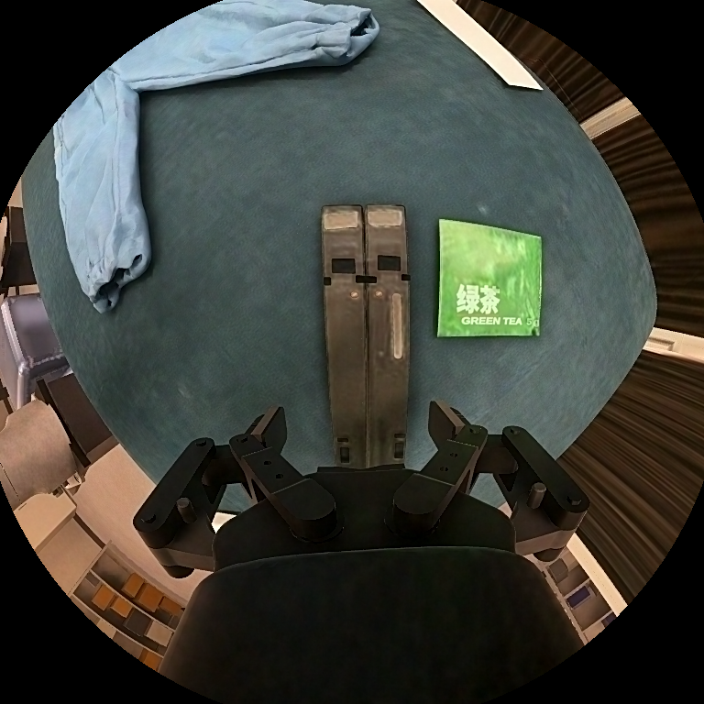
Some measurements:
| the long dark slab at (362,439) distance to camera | 19.0 centimetres |
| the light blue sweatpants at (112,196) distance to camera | 13.2 centimetres |
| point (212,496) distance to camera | 8.6 centimetres |
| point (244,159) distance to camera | 15.7 centimetres |
